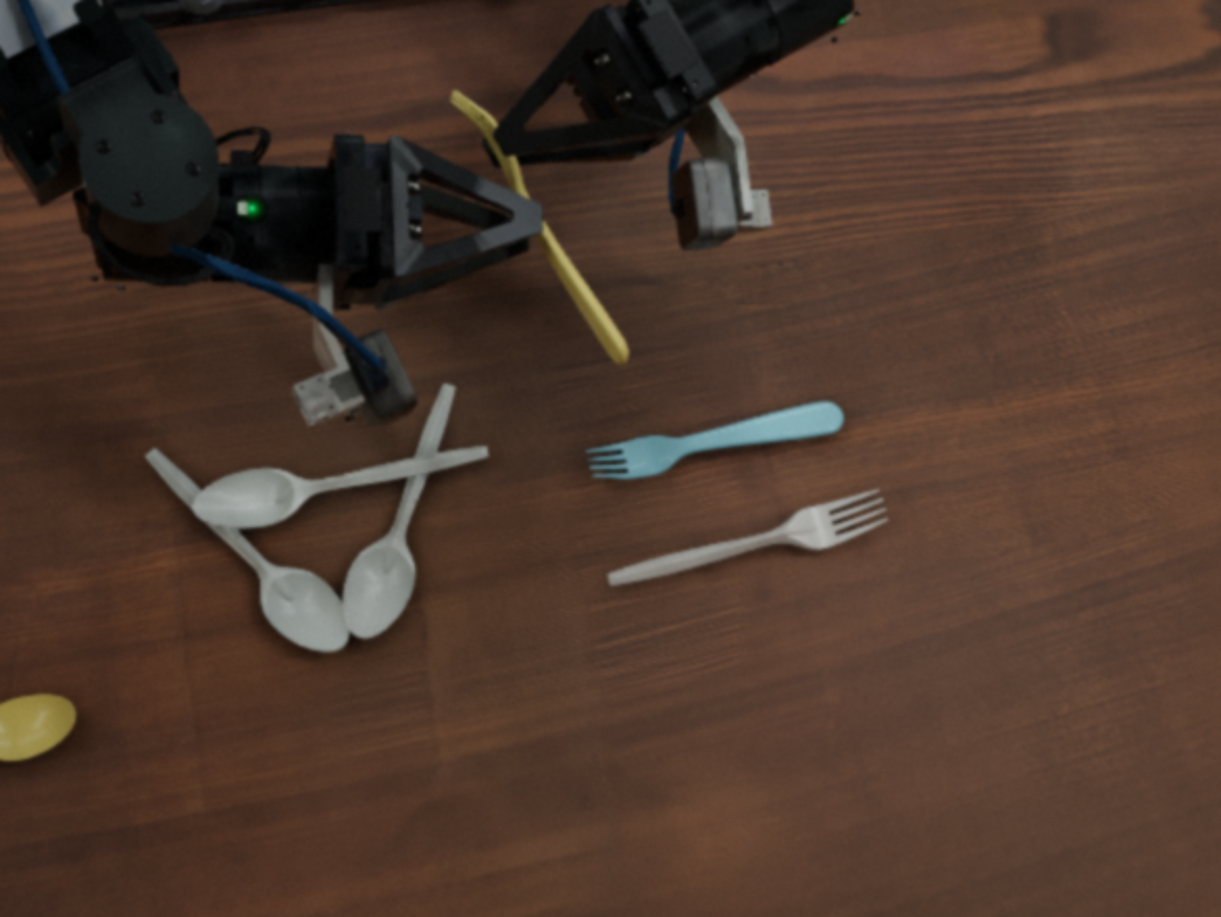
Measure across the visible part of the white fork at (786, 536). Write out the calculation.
Actual size ≈ 16.7 cm
Edges: (609, 583), (885, 510)
Size in pixels = √((885 − 609)² + (583 − 510)²) = 285 px
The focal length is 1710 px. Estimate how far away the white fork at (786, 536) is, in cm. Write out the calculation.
Distance from the camera = focal length × actual size / size in pixels = 1710 × 16.7 / 285 = 100.2 cm
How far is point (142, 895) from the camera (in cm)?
89.1
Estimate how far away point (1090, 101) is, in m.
1.163
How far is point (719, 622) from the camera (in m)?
0.987
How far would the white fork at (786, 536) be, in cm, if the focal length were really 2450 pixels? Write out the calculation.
Distance from the camera = focal length × actual size / size in pixels = 2450 × 16.7 / 285 = 143.6 cm
